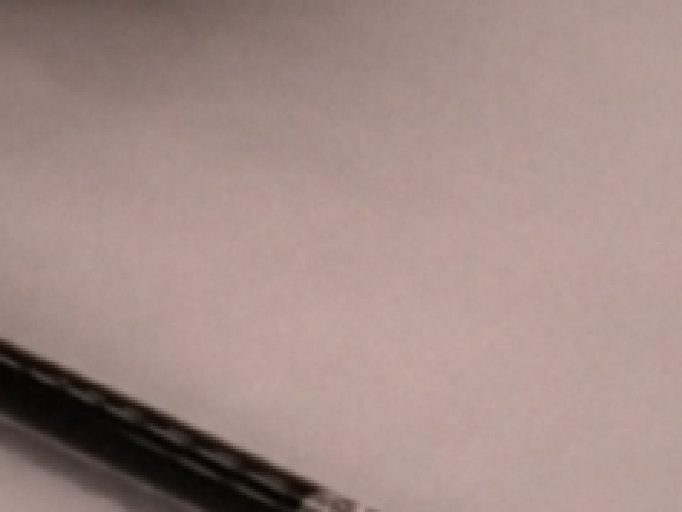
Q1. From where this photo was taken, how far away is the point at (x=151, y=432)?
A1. About 9 inches.

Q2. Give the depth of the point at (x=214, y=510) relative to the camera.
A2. About 9 inches.

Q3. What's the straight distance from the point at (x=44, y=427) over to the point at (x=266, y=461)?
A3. About 1 inch.

